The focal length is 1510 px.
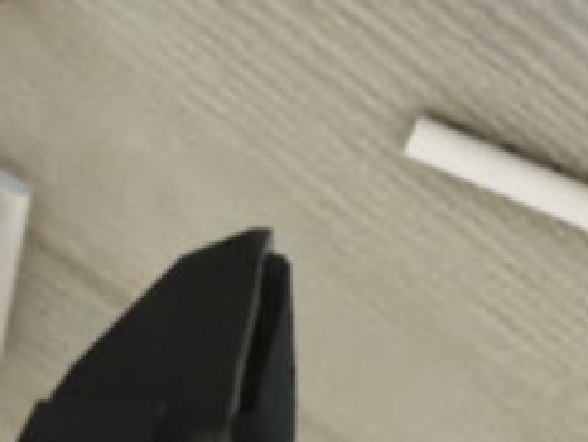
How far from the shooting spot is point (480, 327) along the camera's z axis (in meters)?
0.338

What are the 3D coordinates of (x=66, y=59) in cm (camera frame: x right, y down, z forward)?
(-4.8, -3.4, 32.7)

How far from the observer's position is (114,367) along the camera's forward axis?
140 millimetres

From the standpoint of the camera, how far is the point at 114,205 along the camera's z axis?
1.118 feet

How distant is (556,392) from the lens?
34.2 centimetres

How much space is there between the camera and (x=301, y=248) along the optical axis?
0.337 meters

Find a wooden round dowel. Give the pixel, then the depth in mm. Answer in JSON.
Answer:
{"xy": [470, 162], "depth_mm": 312}

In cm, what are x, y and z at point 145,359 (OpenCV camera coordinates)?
(-1.3, 1.3, 14.1)

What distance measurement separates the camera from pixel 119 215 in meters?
0.342

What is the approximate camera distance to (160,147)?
1.091 ft

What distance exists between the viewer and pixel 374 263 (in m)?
0.336
